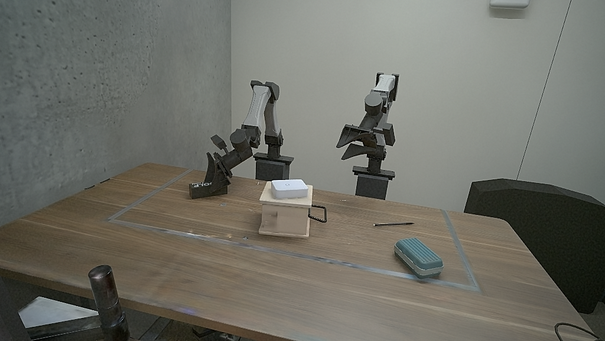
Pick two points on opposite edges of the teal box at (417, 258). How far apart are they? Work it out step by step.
True size: about 7.8 cm
Endpoints: (408, 268), (428, 248)
Apparent size = sqrt((428 - 408)^2 + (268 - 248)^2) = 28 px
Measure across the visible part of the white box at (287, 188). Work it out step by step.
True size: about 11.2 cm
Endpoints: (271, 189), (308, 188)
Apparent size = sqrt((308 - 271)^2 + (189 - 188)^2) = 37 px
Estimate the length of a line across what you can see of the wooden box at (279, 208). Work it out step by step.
True size: about 13.3 cm
Endpoints: (262, 207), (308, 211)
Apparent size = sqrt((308 - 262)^2 + (211 - 207)^2) = 46 px
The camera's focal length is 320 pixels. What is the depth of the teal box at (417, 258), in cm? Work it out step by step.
Depth = focal length * true size / apparent size = 320 * 7.8 / 28 = 89.1 cm
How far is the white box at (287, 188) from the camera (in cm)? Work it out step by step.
Depth = focal length * true size / apparent size = 320 * 11.2 / 37 = 96.9 cm
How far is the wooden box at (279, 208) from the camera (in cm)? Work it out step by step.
Depth = focal length * true size / apparent size = 320 * 13.3 / 46 = 92.5 cm
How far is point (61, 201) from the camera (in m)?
1.04
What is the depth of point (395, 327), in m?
0.65
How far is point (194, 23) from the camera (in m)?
1.65
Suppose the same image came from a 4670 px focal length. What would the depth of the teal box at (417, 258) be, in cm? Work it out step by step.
Depth = focal length * true size / apparent size = 4670 * 7.8 / 28 = 1300.9 cm
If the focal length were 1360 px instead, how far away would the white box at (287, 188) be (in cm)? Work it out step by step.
Depth = focal length * true size / apparent size = 1360 * 11.2 / 37 = 411.7 cm
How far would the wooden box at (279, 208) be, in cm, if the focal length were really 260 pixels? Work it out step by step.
Depth = focal length * true size / apparent size = 260 * 13.3 / 46 = 75.2 cm
